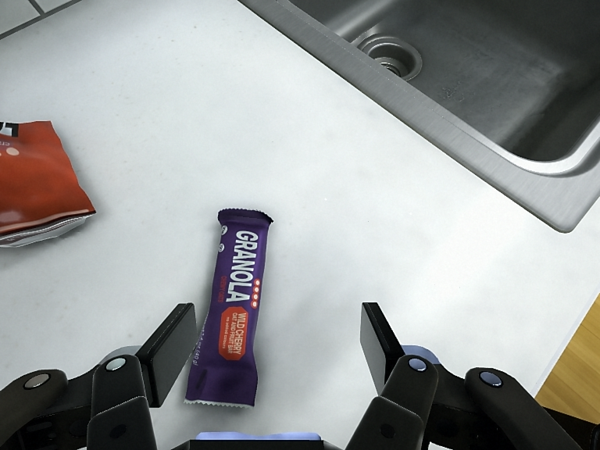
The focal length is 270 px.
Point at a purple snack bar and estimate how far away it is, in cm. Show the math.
Location: (215, 363)
Opposite edges: (218, 405), (246, 209)
Size in pixels = sqrt((246 - 218)^2 + (405 - 209)^2) = 198 px
True size: about 14.1 cm
Distance from the camera = focal length * true size / size in pixels = 270 * 14.1 / 198 = 19.2 cm
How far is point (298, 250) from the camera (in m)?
0.231
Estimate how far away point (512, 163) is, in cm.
25.7
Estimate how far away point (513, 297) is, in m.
0.218
